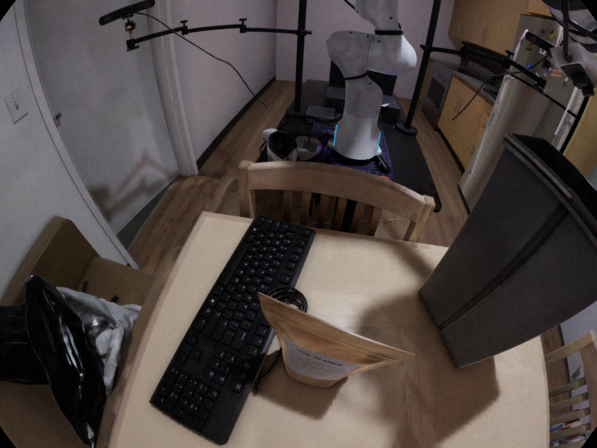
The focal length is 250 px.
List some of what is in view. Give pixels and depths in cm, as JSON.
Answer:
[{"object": "wooden chair", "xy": [250, 181], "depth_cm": 57.0}, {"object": "brown paper pouch", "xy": [312, 363], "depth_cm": 28.1}, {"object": "dark grey bin", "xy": [538, 229], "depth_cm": 18.9}, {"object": "black keyboard", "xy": [241, 342], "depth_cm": 36.5}, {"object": "black bag", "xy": [81, 377], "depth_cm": 27.7}]

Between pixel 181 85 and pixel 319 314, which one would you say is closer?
pixel 319 314

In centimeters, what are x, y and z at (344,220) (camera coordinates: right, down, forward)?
(16.9, -1.4, 89.7)

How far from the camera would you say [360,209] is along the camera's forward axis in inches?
23.41

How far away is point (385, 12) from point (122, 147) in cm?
159.3

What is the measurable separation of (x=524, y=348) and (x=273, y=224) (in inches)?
26.15

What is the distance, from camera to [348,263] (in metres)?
0.51

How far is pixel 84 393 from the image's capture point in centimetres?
27.4

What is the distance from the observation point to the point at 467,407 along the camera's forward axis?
11.40 inches

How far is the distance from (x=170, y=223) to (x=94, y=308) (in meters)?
1.23

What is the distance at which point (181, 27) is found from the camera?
2.118ft

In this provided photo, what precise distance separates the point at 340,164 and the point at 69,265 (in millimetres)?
1116

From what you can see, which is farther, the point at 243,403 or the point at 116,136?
the point at 116,136

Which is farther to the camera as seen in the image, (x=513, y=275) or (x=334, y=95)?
(x=334, y=95)

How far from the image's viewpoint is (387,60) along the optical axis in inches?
20.29

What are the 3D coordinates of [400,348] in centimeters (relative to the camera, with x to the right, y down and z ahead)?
(18.3, 22.4, 38.3)

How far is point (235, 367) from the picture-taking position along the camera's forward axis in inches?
13.28

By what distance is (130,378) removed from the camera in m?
0.31
